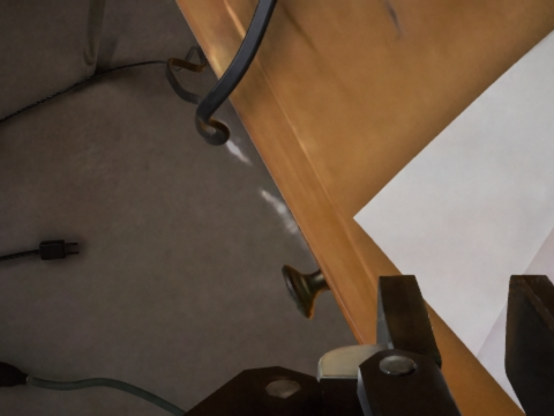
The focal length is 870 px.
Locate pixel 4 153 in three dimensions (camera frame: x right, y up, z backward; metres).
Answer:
(-0.324, 0.065, -1.034)

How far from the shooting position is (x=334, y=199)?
1.053 ft

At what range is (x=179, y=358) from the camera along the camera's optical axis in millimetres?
1137

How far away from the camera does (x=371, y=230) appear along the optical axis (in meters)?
0.30

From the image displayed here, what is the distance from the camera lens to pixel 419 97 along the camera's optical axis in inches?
12.30

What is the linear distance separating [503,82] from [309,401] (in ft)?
0.67

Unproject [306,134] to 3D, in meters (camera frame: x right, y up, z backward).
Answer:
(0.011, 0.026, -0.313)

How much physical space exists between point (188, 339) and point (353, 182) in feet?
2.76

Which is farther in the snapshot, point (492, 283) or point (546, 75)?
point (492, 283)

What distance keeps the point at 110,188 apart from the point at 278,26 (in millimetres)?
787

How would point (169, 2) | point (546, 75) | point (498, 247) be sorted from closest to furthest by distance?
point (546, 75)
point (498, 247)
point (169, 2)

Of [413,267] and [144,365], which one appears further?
[144,365]

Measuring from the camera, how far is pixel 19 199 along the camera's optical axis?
105.2cm

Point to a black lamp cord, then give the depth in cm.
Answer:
[253, 39], 29.1 cm

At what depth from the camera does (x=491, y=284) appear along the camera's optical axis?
330 millimetres

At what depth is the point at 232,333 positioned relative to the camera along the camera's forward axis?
1134 mm

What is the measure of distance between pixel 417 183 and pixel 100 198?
0.81 m

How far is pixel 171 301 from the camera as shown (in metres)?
1.11
